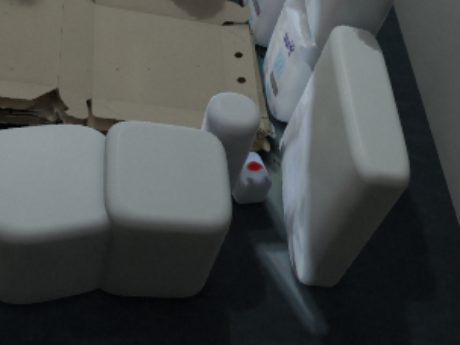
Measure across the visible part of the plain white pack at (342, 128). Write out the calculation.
Physical size ≈ 37.4 cm
Endpoints: (335, 27), (352, 264)
Size in pixels = sqrt((352 - 335)^2 + (264 - 27)^2) = 238 px
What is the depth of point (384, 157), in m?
0.97
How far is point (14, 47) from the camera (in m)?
1.17
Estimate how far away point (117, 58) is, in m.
1.25
